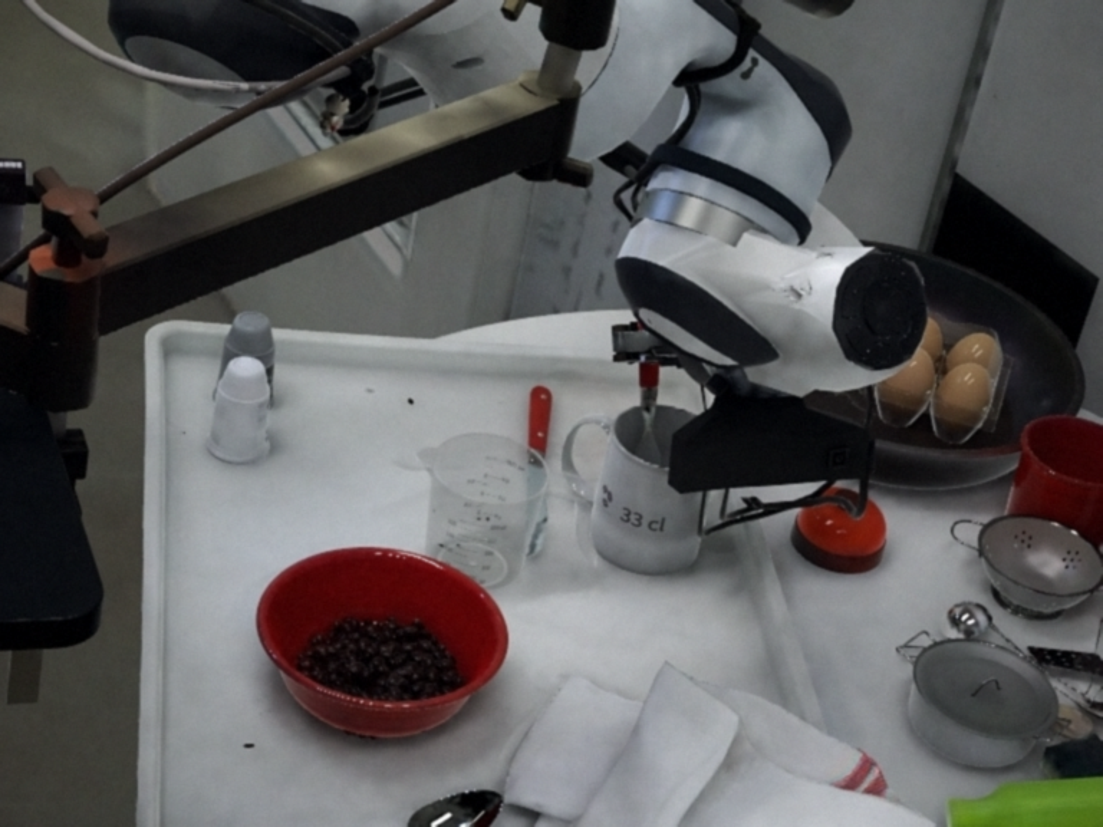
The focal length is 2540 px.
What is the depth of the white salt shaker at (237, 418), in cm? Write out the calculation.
Real size ≈ 7.9 cm
Edge pixels: (237, 357), (237, 464)
Apparent size = 464 − 357 = 107 px
Depth = focal length × real size ÷ apparent size = 2540 × 7.9 ÷ 107 = 187.5 cm
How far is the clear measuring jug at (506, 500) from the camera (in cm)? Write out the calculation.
Real size ≈ 10.1 cm
Edge pixels: (499, 435), (515, 578)
Apparent size = √((515 − 499)² + (578 − 435)²) = 144 px
Depth = focal length × real size ÷ apparent size = 2540 × 10.1 ÷ 144 = 178.2 cm
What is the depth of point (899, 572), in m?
1.88
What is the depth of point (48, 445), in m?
1.38
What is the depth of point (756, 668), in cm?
174.6
